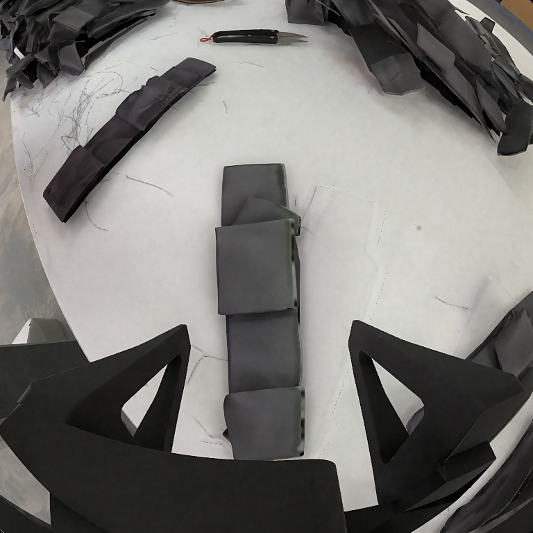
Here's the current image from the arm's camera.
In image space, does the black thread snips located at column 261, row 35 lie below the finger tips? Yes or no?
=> no
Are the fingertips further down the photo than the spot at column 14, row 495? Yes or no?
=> no
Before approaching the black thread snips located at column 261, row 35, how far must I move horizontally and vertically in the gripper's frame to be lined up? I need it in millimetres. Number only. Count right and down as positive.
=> -7, -225
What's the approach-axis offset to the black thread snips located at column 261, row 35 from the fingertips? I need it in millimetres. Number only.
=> 194
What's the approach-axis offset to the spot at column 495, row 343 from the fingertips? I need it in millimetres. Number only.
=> 13
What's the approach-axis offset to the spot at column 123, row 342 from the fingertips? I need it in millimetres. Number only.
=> 33
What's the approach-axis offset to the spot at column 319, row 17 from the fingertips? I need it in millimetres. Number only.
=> 223
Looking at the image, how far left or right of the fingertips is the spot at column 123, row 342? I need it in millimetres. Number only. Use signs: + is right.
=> -102
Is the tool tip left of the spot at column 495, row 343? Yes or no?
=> yes
